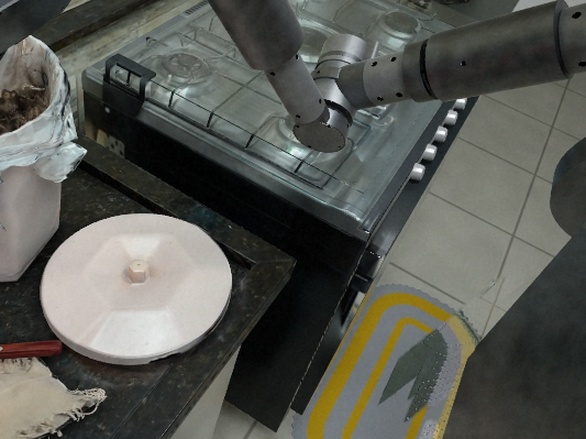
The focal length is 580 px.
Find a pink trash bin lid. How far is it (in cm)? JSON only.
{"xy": [162, 277], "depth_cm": 69.8}
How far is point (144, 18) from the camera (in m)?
1.207
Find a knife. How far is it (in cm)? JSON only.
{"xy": [3, 352], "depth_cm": 61.8}
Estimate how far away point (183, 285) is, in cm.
68.7
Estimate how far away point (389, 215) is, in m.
0.988
